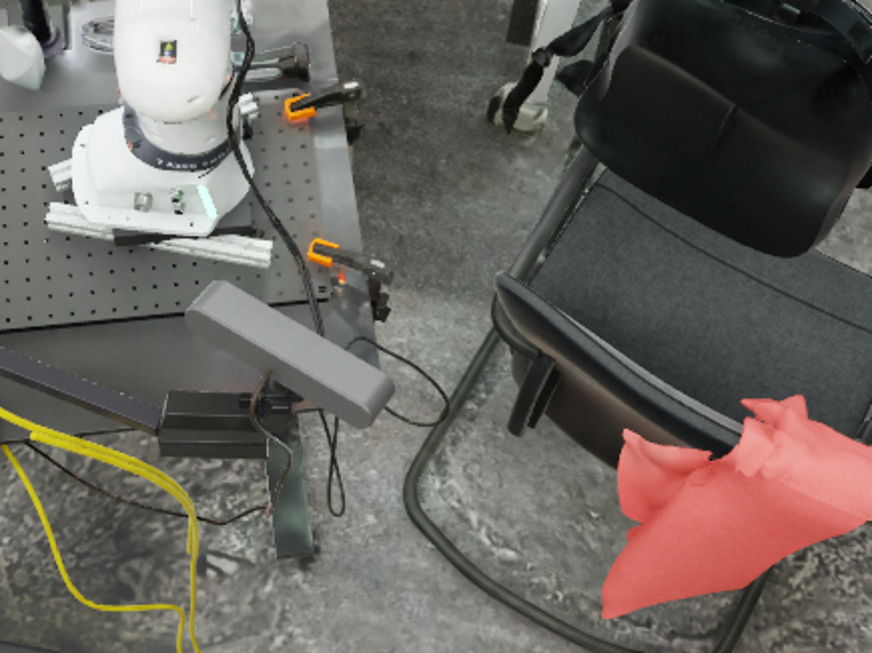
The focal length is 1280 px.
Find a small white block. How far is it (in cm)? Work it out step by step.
Position in the image: (17, 71)
Endpoints: (21, 26), (21, 86)
Apparent size = 86 - 26 = 60 px
Real size ≈ 7.3 cm
Depth = focal length * real size / apparent size = 1280 * 7.3 / 60 = 155.7 cm
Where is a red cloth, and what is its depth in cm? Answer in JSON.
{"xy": [678, 513], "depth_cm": 141.9}
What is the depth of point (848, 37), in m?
1.237
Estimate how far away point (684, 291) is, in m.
1.927
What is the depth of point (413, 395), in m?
2.332
